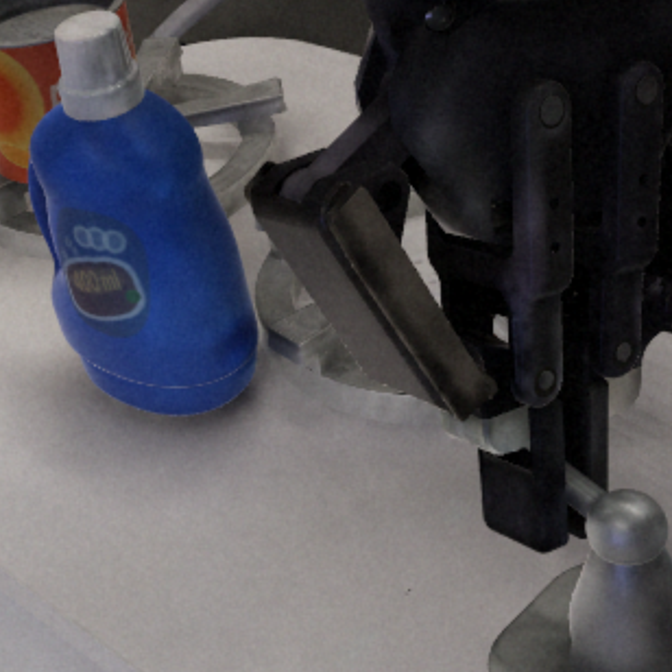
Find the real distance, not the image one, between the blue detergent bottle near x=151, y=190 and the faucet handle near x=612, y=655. About 17.8 cm
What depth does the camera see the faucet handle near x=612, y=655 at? About 32.4 cm
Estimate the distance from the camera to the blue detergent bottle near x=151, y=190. About 40.3 cm
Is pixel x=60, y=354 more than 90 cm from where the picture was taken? No
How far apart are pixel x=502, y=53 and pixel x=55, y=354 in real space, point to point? About 25.0 cm
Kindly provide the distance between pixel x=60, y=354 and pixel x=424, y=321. About 23.5 cm
